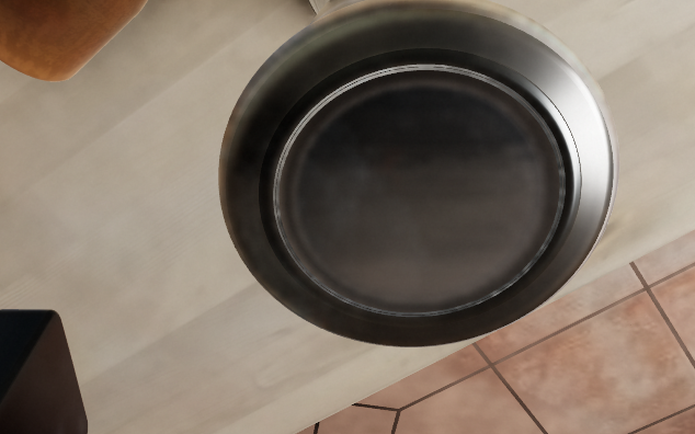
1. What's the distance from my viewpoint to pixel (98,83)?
31.1 cm.
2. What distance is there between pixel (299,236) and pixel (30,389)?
5.1 cm.
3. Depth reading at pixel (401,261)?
12.4 cm.
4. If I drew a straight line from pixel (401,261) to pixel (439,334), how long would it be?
1.7 cm.
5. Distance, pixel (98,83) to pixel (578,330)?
138.8 cm.
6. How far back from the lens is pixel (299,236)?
12.2 cm.
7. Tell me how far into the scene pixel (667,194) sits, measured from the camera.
32.9 cm.
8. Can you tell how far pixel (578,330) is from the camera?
153.1 cm.
